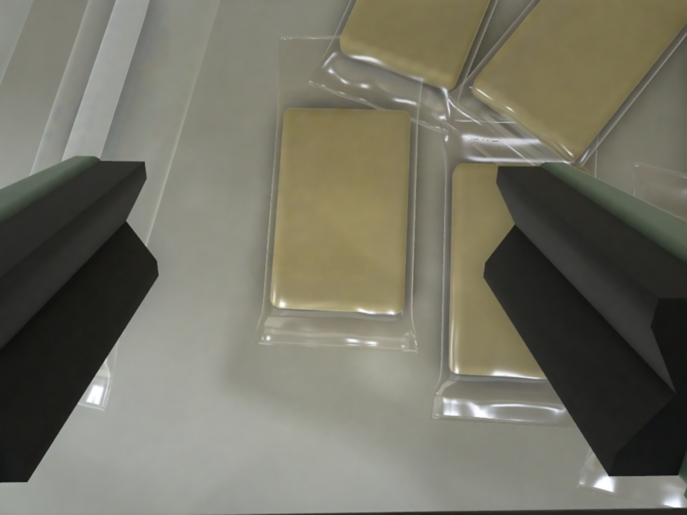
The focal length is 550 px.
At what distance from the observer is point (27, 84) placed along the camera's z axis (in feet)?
0.527

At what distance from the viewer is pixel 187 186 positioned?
0.152 metres

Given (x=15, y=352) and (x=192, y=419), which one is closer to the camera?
(x=15, y=352)

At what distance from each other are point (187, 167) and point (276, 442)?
0.078 meters

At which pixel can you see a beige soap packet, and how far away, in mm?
[329, 265], 136 mm

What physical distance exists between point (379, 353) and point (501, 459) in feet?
0.129

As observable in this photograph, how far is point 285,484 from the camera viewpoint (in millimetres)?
138

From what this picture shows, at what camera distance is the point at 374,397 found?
0.458 ft

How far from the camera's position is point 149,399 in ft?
0.470

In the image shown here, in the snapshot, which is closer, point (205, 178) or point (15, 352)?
point (15, 352)

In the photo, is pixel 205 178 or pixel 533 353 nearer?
pixel 533 353

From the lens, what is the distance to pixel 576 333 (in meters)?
0.071

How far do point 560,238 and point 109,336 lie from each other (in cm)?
6.3

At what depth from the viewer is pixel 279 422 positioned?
0.460 feet

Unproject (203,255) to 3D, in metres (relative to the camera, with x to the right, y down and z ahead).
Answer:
(-0.038, 0.000, 0.149)

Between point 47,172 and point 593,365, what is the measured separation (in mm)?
79

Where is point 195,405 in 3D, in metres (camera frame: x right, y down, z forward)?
(-0.038, 0.038, 0.142)

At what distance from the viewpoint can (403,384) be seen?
0.459 feet
